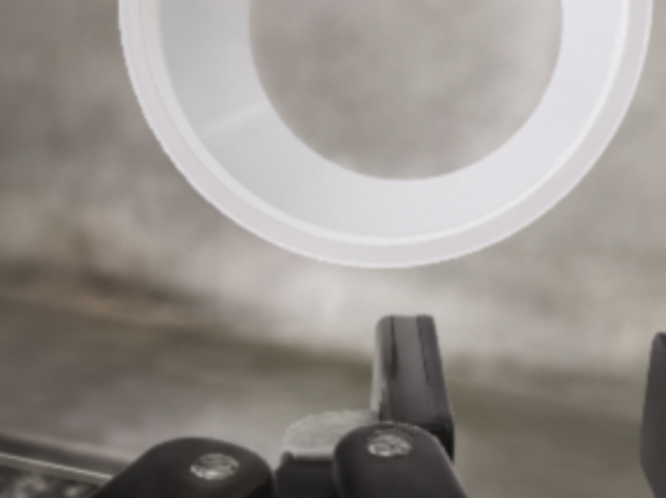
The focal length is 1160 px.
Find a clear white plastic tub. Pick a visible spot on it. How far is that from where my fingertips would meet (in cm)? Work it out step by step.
Where the fingertips would meet: pixel (532, 382), depth: about 17.0 cm
Clear white plastic tub: pixel (182, 73), depth: about 28.0 cm
Ahead = object depth - fingertip depth = 28.0 - 17.0 = 11.0 cm
Right of the fingertips: about -6.9 cm
Down from the fingertips: about -6.0 cm
Distance = sqrt(ahead^2 + right^2 + down^2) = sqrt(11.0^2 + (-6.9)^2 + (-6.0)^2) = 14.3 cm
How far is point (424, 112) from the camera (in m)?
0.327
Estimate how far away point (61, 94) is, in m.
0.336
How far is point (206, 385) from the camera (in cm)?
26.3
